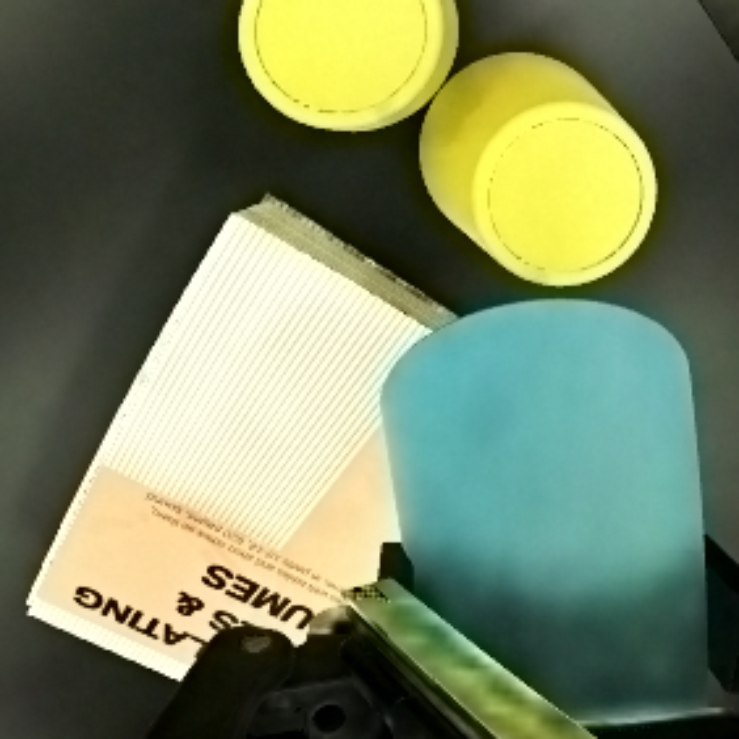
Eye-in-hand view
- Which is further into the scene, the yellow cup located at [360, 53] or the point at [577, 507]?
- the yellow cup located at [360, 53]
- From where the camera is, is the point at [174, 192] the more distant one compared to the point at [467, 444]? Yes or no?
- yes
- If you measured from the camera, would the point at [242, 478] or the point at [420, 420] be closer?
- the point at [420, 420]
